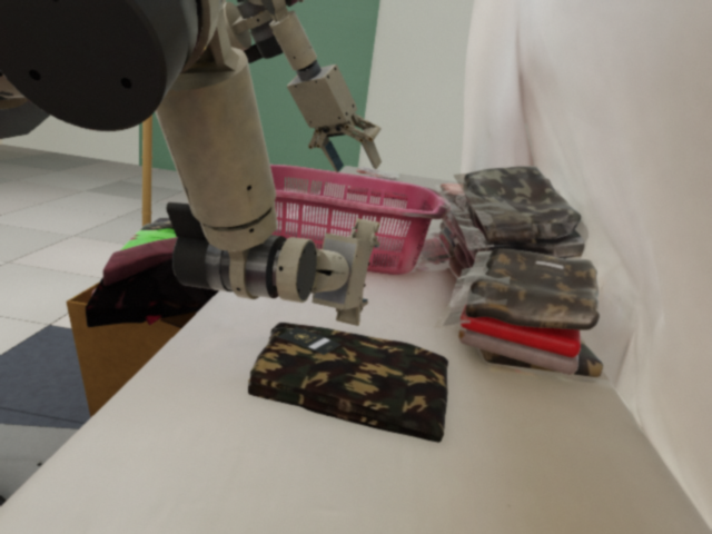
Need to know if the green camouflage pants seen at (295, 354) is further from the camera than the dark camouflage packet seen at (524, 282).
Answer:
No.
Camera-to-point at (601, 137) range, in centimetres? Roughly is fine. Reply in plain English.
Answer:
The depth is 83 centimetres.
Tell me the distance from the viewpoint to the pink plastic basket seen at (429, 206). Measure in centimetres. Roughly is fine. Reply in plain English.
Answer:
Around 144 centimetres.
Out of the point at (253, 105) and the pale slab seen at (544, 358), which one is the farther away? Reply in plain English.
Answer:
Farther: the pale slab seen at (544, 358)
How far is the point at (287, 230) located from the maroon garment seen at (154, 254), in centimetres? Roughly is fine. Reply in plain English.
Answer:
30 centimetres
is the maroon garment seen at (154, 254) nearer to camera compared to the point at (617, 47)
Answer:
No.
Is the point at (655, 357) or the point at (287, 230) the nearer one? Reply in plain English.
Answer:
Looks like the point at (655, 357).
